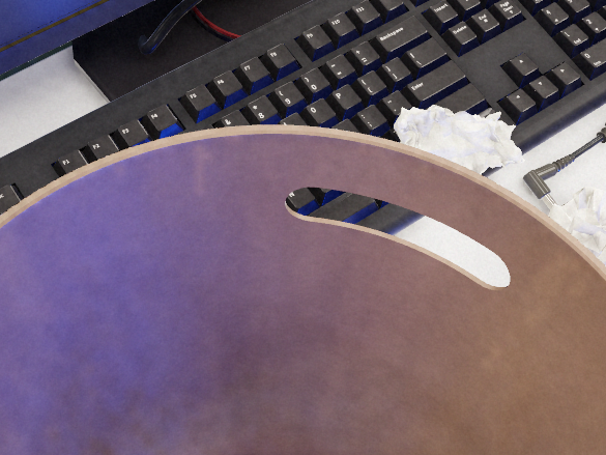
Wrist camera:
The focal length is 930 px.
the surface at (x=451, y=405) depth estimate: 0.34 meters
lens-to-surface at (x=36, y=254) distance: 0.26 meters
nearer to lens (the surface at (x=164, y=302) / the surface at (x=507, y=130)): The surface at (x=164, y=302)
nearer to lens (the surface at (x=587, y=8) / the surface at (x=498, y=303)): The surface at (x=498, y=303)
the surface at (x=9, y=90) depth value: 0.59 meters
